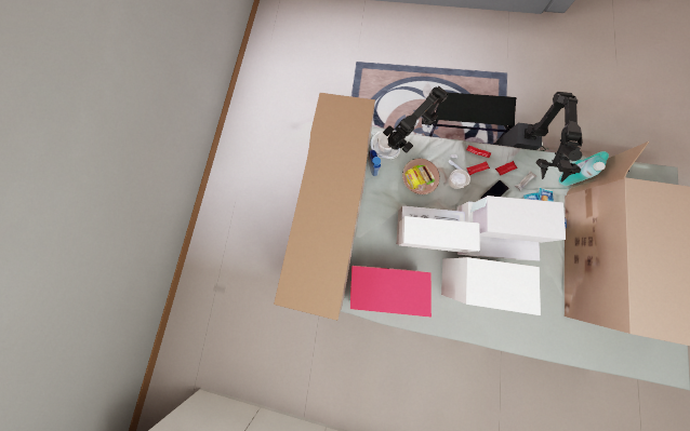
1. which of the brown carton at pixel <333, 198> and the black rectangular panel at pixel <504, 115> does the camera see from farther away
My answer is the black rectangular panel.
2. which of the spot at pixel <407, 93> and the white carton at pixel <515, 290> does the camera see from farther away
My answer is the spot at pixel <407, 93>.
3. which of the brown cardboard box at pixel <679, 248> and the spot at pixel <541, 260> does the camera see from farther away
My answer is the spot at pixel <541, 260>.
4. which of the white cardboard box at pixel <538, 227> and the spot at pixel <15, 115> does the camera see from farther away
My answer is the white cardboard box at pixel <538, 227>.
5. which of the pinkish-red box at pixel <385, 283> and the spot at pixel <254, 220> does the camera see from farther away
My answer is the spot at pixel <254, 220>.
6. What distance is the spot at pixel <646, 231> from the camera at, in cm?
It's about 165 centimeters away.
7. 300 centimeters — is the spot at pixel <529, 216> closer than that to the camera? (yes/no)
yes
